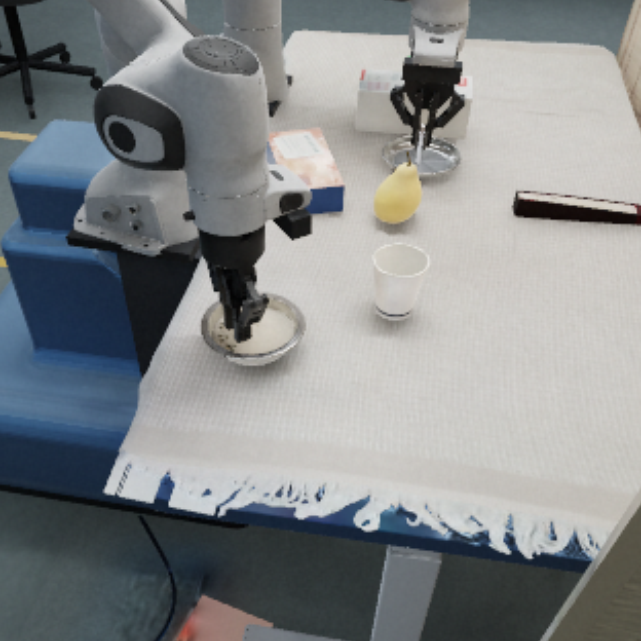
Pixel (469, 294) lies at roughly 107.0 cm from the camera.
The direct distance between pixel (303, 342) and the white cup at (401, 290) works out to 14.6 cm.
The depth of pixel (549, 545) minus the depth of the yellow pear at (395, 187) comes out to -40.5 cm.
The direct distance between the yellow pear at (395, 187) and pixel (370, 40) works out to 79.3 cm.
